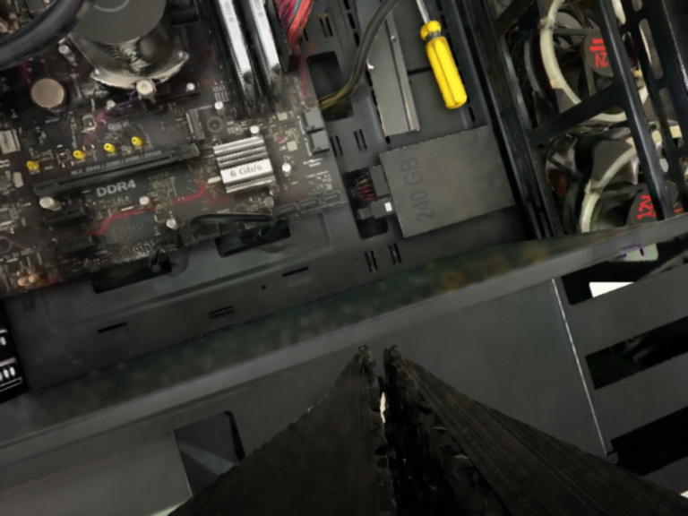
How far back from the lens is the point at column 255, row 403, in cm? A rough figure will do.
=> ~14 cm
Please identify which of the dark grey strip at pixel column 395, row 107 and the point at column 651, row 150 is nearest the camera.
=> the point at column 651, row 150
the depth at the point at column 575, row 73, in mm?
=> ~348 mm
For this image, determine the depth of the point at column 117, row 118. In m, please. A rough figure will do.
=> ~0.30 m
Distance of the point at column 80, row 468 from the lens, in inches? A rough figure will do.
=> ~6 in
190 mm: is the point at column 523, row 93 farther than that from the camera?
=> yes
